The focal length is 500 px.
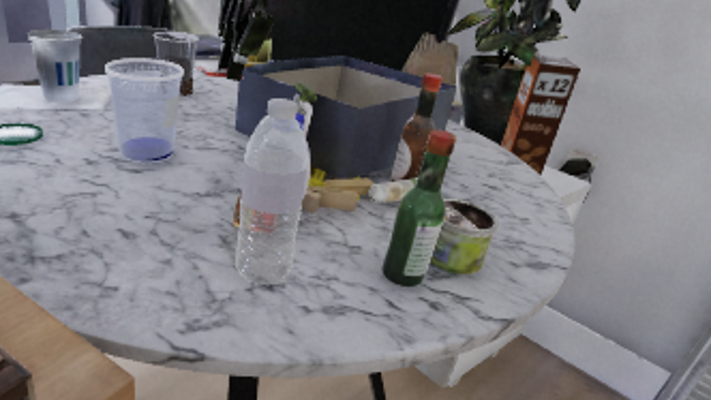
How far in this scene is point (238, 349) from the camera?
0.44m

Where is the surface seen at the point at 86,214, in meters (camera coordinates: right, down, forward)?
(-0.343, 0.019, 0.577)

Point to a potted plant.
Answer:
(502, 73)

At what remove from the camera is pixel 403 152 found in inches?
31.25

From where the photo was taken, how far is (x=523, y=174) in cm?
97.9

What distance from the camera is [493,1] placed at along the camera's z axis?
51.14 inches

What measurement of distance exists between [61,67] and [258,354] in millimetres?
745

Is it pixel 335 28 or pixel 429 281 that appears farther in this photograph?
pixel 335 28

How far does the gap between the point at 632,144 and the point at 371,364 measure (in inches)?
49.59

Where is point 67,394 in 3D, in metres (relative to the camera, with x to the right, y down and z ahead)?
(-0.194, 0.131, 0.298)

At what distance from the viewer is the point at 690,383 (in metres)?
1.37

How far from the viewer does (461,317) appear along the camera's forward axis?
1.812 ft

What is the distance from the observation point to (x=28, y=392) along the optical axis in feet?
0.88

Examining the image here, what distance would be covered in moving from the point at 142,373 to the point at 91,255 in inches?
35.75

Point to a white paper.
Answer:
(11,99)

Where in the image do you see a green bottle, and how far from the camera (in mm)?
(410,251), 556 mm

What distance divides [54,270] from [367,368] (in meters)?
0.34

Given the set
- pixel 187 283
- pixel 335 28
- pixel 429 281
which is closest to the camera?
pixel 187 283

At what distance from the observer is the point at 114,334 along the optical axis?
0.42 metres

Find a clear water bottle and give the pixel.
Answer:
[264,174]

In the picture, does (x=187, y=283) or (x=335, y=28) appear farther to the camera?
(x=335, y=28)
